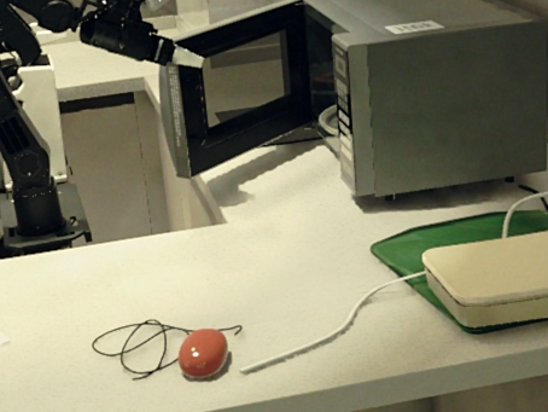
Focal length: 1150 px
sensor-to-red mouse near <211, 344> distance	146 cm
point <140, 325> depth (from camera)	158 cm
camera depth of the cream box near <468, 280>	151 cm
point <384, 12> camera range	207 cm
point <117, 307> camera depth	166 cm
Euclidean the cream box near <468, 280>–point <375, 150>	45 cm
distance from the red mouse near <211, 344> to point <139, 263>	39 cm
